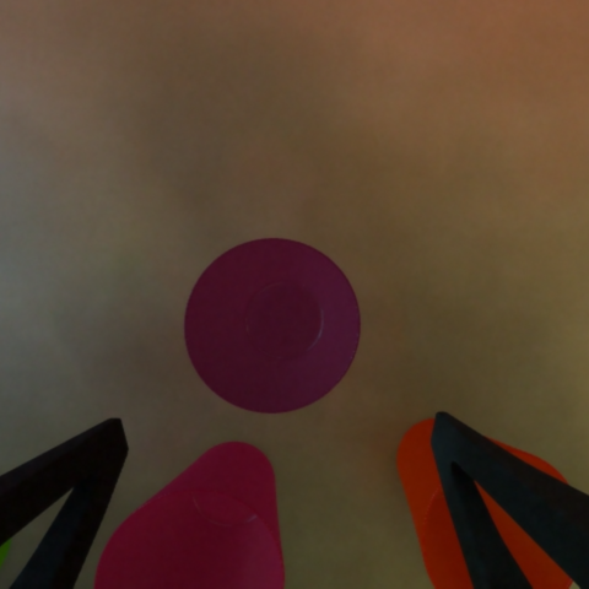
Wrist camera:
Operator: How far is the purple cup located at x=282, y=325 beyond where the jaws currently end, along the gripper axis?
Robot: Looks like 12.2 cm.
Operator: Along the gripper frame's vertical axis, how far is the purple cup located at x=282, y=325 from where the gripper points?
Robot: The gripper should go 2.6 cm down.
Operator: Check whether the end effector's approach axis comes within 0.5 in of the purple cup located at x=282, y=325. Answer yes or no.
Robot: No.
